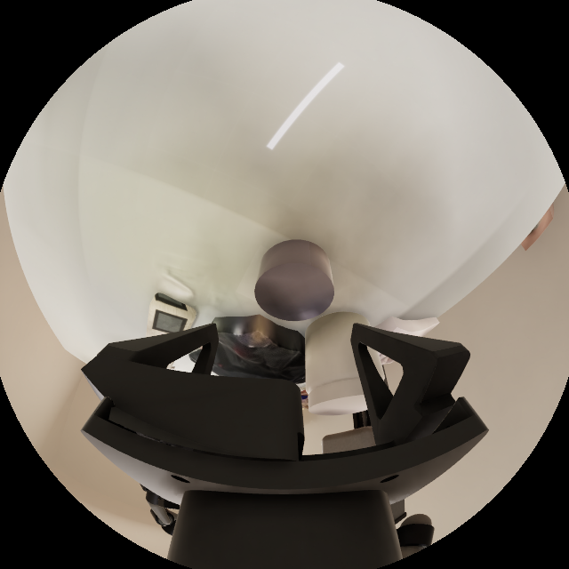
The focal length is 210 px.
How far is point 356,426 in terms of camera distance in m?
0.50

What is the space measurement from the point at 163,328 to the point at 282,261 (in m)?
0.15

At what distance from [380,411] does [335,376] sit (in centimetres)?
5.8

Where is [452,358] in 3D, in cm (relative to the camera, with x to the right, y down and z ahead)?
(5.6, 2.5, 4.9)

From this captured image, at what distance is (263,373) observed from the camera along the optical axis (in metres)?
0.22

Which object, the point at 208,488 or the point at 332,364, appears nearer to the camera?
the point at 208,488

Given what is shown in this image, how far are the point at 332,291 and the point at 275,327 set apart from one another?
85 millimetres

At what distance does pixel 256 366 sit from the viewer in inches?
8.21

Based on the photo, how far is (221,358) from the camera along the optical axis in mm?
213

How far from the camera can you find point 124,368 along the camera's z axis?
45 mm

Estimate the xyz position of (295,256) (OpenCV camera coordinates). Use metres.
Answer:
(0.007, -0.017, 0.126)

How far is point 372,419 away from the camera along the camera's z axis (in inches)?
3.39

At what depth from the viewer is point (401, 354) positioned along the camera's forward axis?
7.0 centimetres

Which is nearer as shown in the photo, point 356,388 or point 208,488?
point 208,488

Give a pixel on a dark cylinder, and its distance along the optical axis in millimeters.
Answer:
[284, 280], 131 millimeters

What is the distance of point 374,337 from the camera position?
0.308 feet

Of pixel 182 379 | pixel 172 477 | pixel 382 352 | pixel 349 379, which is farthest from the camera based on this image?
pixel 349 379

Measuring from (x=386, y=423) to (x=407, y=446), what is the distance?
0.06 m
